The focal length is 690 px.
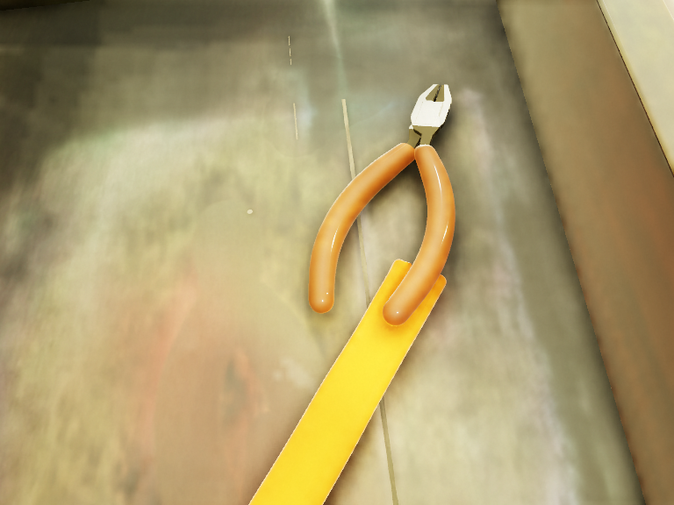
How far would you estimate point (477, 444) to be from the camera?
0.715 feet

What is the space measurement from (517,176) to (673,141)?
0.11 metres

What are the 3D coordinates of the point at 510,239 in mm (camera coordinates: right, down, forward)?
(66, -5, 261)

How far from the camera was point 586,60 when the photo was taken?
0.715 feet

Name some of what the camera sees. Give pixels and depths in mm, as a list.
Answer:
- side cutters [440, 232]: 245 mm

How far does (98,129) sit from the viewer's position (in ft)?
1.04

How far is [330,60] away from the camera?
1.083 ft

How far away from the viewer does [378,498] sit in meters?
0.21

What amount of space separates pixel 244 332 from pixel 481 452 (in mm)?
92

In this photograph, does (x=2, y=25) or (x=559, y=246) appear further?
(x=2, y=25)

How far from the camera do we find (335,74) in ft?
1.06

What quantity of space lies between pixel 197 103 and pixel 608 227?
19.5 cm

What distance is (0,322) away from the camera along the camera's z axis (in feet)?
0.86

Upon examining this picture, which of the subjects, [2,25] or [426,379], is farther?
[2,25]

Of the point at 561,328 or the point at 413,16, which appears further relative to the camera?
the point at 413,16

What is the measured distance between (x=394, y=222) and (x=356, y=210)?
16mm

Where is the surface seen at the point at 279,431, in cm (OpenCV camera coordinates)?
(-1.9, 5.9, 22.7)

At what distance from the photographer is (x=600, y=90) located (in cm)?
20.8
